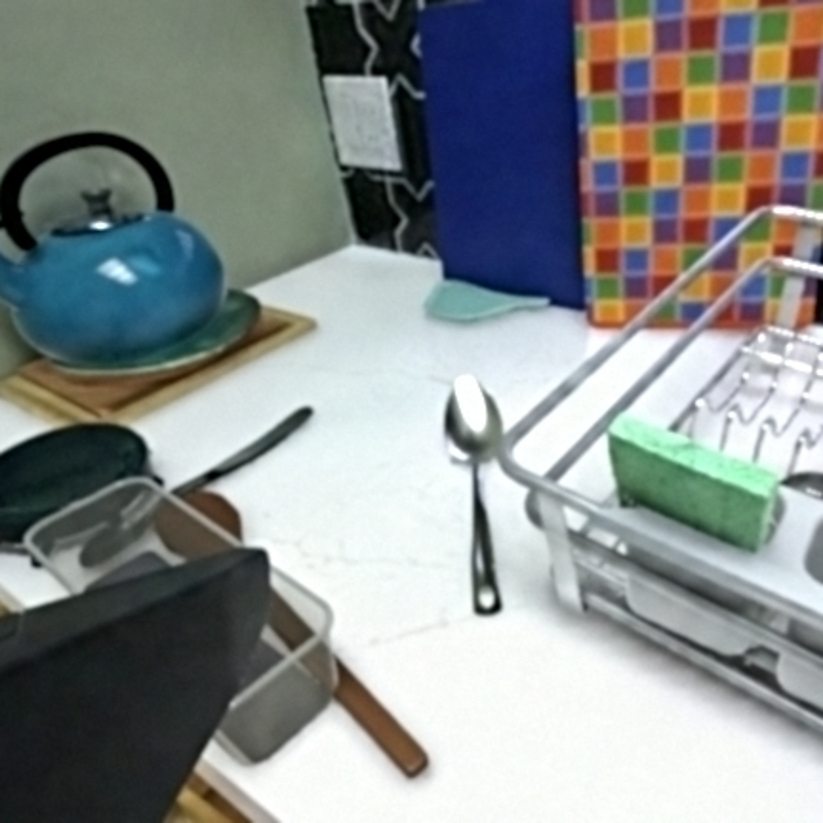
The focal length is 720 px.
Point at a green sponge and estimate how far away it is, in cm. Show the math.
Pixel: (671, 477)
Opposite edges: (609, 456), (771, 511)
Size in pixels = √((771 − 609)² + (511 − 456)²) = 171 px
Physical size ≈ 6.8 cm
Depth = focal length × physical size ÷ size in pixels = 720 × 6.8 ÷ 171 = 28.6 cm
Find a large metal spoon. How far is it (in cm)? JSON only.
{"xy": [475, 444], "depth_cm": 59.5}
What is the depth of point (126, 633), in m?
0.071
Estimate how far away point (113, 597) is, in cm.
7.6
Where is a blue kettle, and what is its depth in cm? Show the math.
Pixel: (109, 321)
Opposite edges: (15, 324), (173, 190)
Size in pixels = √((173 − 15)² + (324 − 190)²) = 207 px
Physical size ≈ 19.9 cm
Depth = focal length × physical size ÷ size in pixels = 720 × 19.9 ÷ 207 = 69.2 cm
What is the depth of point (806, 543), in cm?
29.6
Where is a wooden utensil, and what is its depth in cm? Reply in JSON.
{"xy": [395, 736], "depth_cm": 35.9}
